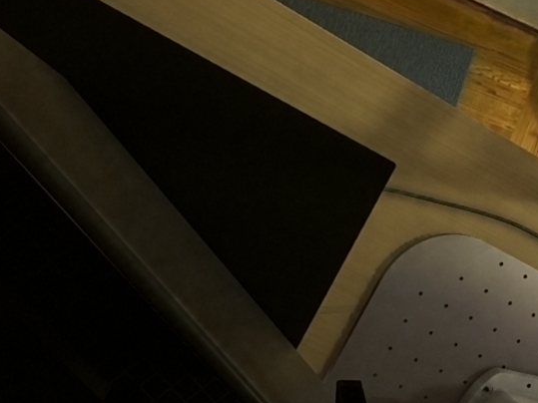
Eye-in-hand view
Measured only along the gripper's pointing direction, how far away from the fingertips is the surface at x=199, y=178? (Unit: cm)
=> That'd be 21.5 centimetres.
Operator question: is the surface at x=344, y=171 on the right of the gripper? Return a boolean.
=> true
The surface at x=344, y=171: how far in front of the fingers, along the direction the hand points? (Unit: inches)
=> Something like 9.1 inches.
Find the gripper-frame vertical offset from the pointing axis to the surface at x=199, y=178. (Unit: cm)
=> Go 2.0 centimetres up.
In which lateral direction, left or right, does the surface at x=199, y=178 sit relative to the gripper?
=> My answer: left.
